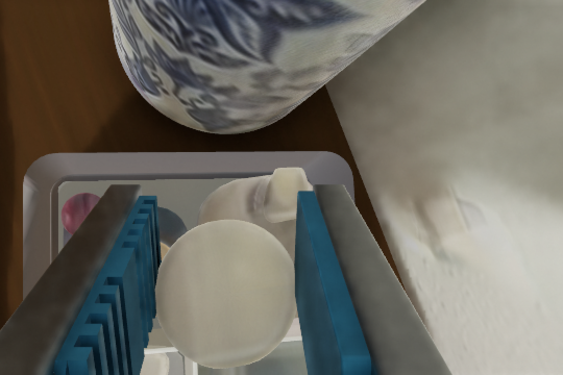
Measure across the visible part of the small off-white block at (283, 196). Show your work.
True span ~ 1.9 cm
Endpoints: (271, 222), (297, 167)
Apparent span = sqrt((297 - 271)**2 + (222 - 167)**2) = 61 px
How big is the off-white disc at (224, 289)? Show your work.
True span ~ 2.8 cm
Endpoints: (221, 219), (229, 367)
Apparent span = sqrt((229 - 221)**2 + (367 - 219)**2) = 148 px
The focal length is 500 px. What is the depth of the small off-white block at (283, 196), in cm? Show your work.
Distance from the camera = focal length * true span / apparent span = 500 * 1.9 / 61 = 15.6 cm
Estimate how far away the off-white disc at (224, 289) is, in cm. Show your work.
Distance from the camera = focal length * true span / apparent span = 500 * 2.8 / 148 = 9.5 cm
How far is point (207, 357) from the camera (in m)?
0.092
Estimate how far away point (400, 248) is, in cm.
19.4
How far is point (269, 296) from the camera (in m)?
0.097
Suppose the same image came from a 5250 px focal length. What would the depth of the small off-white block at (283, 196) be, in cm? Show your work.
Distance from the camera = focal length * true span / apparent span = 5250 * 1.9 / 61 = 163.5 cm
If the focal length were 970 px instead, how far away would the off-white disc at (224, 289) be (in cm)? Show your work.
Distance from the camera = focal length * true span / apparent span = 970 * 2.8 / 148 = 18.4 cm
